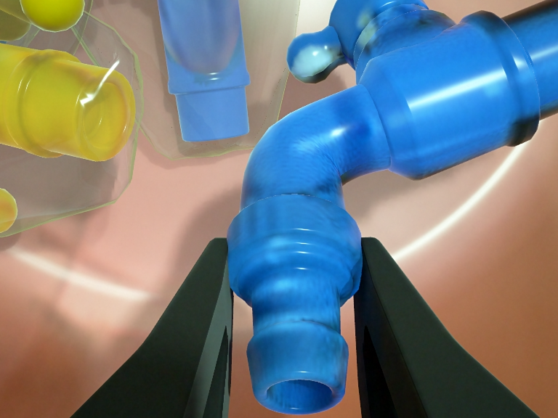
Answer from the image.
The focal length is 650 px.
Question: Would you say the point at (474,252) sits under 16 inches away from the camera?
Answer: yes

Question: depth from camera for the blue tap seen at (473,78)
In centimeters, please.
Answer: 11.3

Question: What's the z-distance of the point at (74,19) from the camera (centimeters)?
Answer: 12.4

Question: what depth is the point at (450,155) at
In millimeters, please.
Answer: 118

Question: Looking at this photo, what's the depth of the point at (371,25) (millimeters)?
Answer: 132

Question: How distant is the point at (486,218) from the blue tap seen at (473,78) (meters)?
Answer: 0.092

